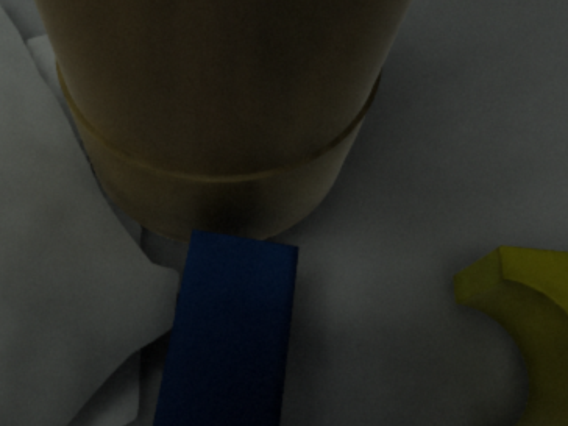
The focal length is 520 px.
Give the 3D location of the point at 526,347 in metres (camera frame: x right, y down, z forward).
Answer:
(0.071, 0.040, 0.167)

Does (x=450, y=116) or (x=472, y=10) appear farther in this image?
(x=472, y=10)

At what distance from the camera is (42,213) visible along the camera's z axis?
141 millimetres

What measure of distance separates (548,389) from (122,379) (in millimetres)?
120

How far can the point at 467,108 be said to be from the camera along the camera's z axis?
20.9 cm

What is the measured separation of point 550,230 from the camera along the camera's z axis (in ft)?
0.63

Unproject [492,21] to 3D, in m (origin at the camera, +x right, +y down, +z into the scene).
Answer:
(0.084, -0.079, 0.230)

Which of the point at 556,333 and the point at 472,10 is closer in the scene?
the point at 556,333

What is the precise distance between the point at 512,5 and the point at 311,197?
0.14m

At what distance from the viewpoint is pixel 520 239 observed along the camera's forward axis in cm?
18.8

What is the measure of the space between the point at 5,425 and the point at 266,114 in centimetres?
10.0

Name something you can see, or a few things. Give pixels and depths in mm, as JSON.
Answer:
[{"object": "blue block", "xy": [223, 401], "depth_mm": 123}]

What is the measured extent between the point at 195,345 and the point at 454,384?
8.3 cm

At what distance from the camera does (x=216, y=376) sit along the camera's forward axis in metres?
0.12

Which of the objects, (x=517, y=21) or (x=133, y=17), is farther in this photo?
(x=517, y=21)

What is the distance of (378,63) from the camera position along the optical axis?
0.395 ft

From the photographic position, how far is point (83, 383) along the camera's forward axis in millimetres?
128

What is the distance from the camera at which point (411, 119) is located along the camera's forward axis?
0.20 meters
